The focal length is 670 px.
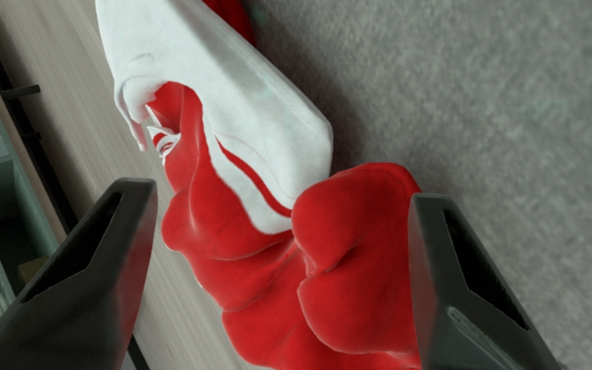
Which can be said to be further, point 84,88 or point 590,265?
point 84,88

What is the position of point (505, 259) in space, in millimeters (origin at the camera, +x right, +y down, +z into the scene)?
(54, 19, 174)

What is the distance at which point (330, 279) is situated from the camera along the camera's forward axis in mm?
175

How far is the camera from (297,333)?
0.240 meters

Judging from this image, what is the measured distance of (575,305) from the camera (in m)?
0.161

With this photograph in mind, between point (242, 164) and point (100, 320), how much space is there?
0.148 meters

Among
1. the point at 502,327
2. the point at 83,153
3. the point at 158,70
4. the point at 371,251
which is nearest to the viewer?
the point at 502,327

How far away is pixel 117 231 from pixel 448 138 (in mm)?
113

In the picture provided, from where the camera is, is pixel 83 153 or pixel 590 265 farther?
pixel 83 153

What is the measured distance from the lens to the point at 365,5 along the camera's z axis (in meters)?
0.186

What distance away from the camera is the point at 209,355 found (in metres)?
1.523

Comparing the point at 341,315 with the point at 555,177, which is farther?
the point at 341,315

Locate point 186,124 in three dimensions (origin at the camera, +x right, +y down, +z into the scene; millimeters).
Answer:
(-42, -23, 255)

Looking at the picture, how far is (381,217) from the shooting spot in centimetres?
16.9

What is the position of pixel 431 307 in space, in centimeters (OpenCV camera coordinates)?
(1.6, 1.5, 8.1)

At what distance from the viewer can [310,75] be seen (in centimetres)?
22.1

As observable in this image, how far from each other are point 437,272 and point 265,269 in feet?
0.517

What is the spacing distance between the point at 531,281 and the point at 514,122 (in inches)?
1.67

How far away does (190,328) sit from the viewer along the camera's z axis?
1583 mm

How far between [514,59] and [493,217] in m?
0.043

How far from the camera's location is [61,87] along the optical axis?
189.2cm

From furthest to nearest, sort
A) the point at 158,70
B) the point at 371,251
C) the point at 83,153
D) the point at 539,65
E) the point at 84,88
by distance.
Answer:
the point at 83,153
the point at 84,88
the point at 158,70
the point at 371,251
the point at 539,65
